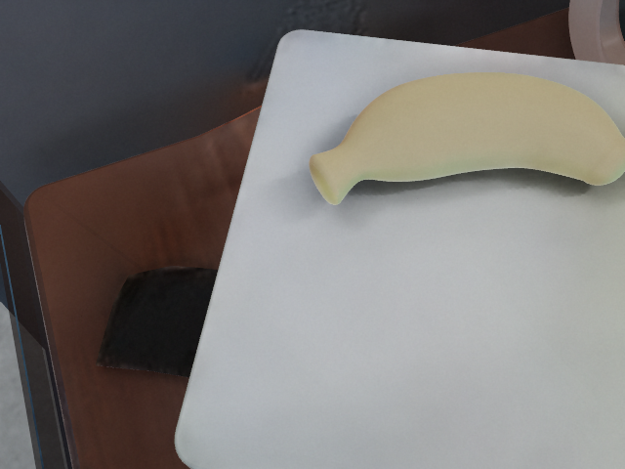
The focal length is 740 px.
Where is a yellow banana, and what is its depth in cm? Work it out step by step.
Pixel: (413, 138)
Opposite edges: (340, 143), (614, 122)
Size in pixels = √((614 - 340)² + (143 - 122)²) = 275 px
Actual size ≈ 8.1 cm
Depth = focal length × actual size / size in pixels = 740 × 8.1 / 275 = 21.8 cm
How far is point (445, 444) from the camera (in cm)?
20.3
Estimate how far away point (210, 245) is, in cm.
34.4
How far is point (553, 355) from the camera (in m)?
0.212
